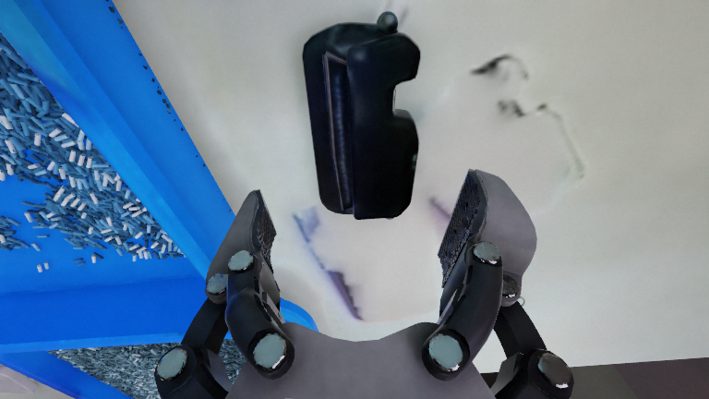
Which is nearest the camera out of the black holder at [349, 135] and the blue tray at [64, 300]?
The black holder.
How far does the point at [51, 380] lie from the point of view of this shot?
13.1 in.
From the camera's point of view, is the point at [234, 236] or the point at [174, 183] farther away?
The point at [174, 183].
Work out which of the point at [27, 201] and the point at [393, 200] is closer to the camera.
The point at [393, 200].
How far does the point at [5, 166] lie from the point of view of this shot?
6.9 in.
